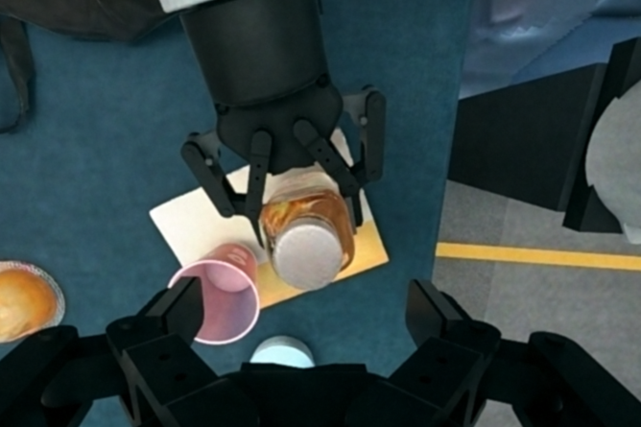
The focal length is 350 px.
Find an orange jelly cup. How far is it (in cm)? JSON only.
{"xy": [29, 296], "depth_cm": 37.6}
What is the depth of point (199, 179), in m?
0.24
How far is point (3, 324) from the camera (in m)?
0.36
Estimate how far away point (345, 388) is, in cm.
7.9
